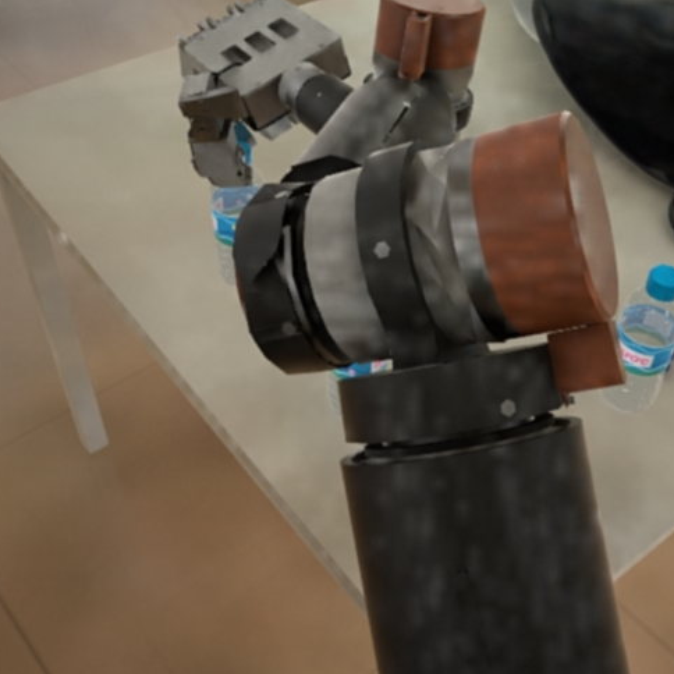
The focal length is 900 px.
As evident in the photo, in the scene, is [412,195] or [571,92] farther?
[571,92]

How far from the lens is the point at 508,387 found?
0.352 meters

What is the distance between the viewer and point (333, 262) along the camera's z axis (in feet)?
1.215

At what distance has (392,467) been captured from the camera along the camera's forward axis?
0.354 m

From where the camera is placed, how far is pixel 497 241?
0.340 meters

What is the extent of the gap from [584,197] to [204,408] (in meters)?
0.606

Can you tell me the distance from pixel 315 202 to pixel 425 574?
0.159m

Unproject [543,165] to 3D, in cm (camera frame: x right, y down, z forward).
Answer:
(7.7, -6.4, 33.4)

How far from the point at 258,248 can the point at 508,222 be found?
0.111 metres

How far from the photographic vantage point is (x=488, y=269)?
0.344 metres

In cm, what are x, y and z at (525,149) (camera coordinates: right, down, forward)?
(7.2, -7.2, 34.1)

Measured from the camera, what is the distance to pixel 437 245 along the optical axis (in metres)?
0.351

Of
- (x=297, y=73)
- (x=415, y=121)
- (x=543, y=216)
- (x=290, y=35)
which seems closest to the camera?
(x=543, y=216)

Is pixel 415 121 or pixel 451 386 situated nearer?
pixel 451 386

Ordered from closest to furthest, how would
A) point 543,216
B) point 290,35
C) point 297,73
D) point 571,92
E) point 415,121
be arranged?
point 543,216, point 415,121, point 297,73, point 290,35, point 571,92

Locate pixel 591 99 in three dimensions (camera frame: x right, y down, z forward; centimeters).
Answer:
(32.7, -30.5, 114.4)

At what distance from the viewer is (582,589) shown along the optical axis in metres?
0.352

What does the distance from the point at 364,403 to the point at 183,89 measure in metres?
0.453

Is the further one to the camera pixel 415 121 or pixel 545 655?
pixel 415 121

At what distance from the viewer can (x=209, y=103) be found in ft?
2.375

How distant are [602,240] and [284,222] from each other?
0.445ft

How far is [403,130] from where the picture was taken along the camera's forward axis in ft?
1.606

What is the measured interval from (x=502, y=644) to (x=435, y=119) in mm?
306
